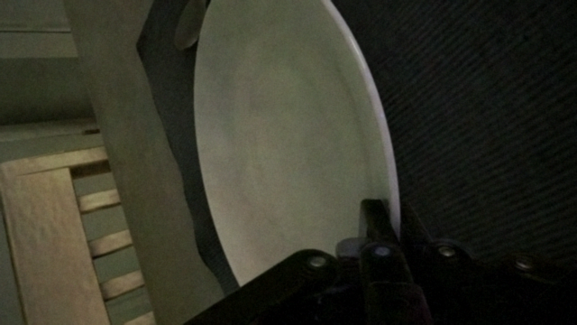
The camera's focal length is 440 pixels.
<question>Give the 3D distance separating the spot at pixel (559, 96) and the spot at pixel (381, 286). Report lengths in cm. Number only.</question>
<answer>9.7</answer>
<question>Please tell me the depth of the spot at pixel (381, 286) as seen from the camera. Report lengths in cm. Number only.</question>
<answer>9.8</answer>
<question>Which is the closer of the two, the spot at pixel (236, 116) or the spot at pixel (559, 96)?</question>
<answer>spot at pixel (559, 96)</answer>
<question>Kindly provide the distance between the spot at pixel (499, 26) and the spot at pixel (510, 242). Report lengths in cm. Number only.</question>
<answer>7.9</answer>
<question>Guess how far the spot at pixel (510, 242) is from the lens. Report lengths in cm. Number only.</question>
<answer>16.7</answer>
